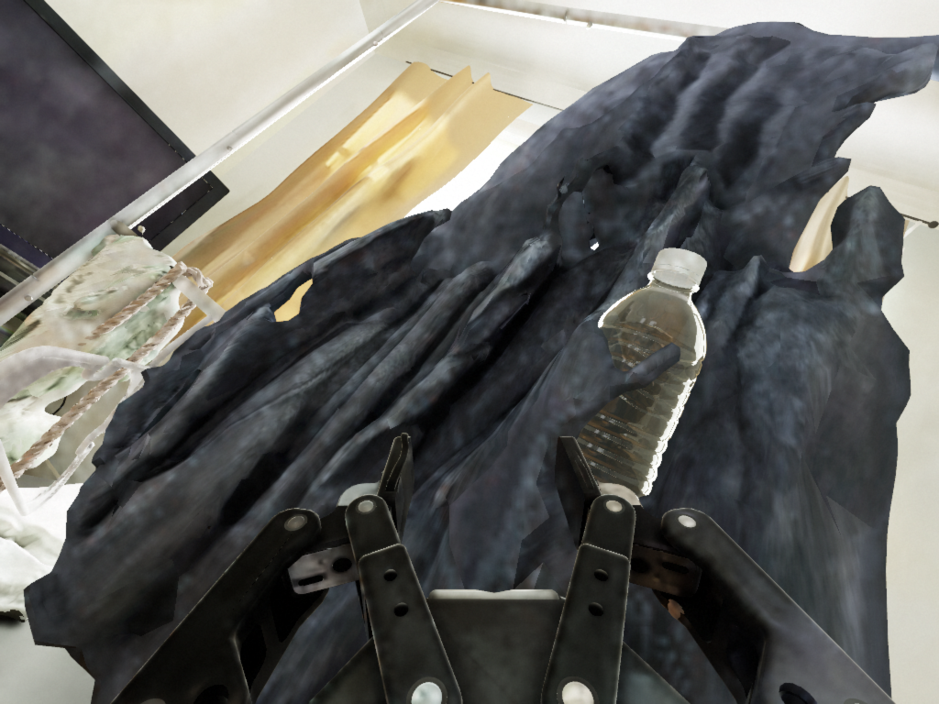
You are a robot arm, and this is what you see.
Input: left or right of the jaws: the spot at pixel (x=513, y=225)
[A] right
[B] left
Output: A
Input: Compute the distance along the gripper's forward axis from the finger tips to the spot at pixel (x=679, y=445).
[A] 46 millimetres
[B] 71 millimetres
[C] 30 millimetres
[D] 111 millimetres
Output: A
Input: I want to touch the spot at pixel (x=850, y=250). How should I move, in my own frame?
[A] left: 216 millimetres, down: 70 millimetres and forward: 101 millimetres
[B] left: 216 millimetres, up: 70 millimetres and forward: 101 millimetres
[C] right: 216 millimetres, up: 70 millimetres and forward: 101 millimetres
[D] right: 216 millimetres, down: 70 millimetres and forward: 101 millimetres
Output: C
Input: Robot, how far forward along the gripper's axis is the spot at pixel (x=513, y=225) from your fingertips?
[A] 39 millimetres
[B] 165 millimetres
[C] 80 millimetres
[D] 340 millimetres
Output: D
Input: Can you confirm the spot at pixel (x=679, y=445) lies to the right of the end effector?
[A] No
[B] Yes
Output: B
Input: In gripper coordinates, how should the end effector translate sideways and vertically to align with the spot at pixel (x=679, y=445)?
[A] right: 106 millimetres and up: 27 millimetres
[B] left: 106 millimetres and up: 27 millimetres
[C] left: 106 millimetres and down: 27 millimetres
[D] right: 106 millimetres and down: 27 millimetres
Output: D
